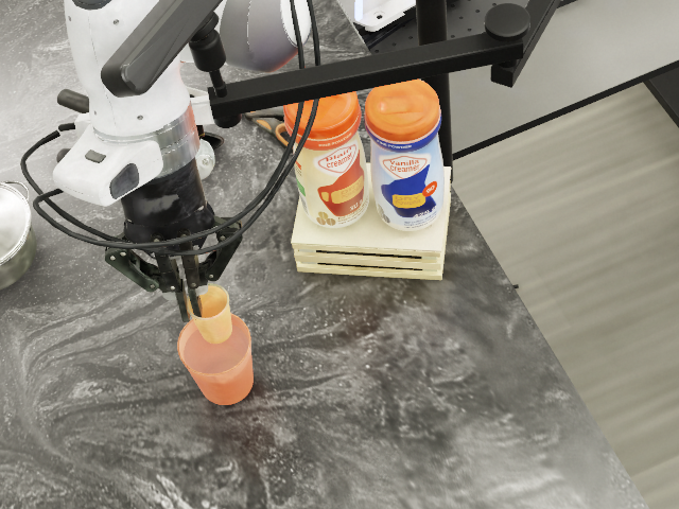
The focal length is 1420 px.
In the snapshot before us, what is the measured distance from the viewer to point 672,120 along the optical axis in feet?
9.349

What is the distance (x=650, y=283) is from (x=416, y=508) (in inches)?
53.84

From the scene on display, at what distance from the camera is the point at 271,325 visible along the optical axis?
1520 millimetres

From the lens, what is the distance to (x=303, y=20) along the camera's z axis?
1.213 meters

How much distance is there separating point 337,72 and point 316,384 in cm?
42.6

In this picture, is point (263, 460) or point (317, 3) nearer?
point (263, 460)

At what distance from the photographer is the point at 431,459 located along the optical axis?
4.638 feet

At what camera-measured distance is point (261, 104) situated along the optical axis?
1.160 meters

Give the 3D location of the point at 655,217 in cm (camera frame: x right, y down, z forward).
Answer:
(60.4, -7.0, 272.3)

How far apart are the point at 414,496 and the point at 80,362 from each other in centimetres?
39.1

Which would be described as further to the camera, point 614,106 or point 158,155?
point 614,106

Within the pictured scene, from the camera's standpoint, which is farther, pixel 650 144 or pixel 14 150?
pixel 650 144

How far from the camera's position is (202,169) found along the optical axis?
163.0cm

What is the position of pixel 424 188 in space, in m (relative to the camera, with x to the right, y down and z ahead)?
(0.086, -0.067, 1.438)

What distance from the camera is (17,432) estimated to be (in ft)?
4.840

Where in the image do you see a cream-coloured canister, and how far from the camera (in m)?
(338, 204), 1.470 m

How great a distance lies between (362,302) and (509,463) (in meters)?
0.244

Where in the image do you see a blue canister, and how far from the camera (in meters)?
(415, 183), 1.428 meters

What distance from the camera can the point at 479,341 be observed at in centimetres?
148.4
